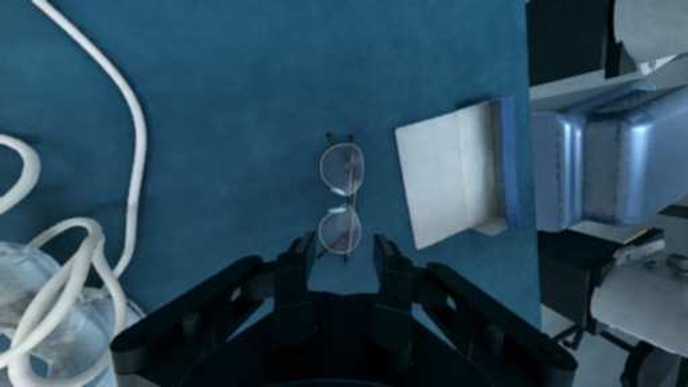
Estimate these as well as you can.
Measured from the camera, the point at x=653, y=49 sits behind the white garment steamer at x=12, y=359 by 0.188 meters.
Measured from the camera, the open box at x=442, y=180 sits behind the glasses at x=340, y=231 by 0.040 meters.
Measured from the camera, the point at x=569, y=286 sits behind the point at x=563, y=70 by 0.096 meters.
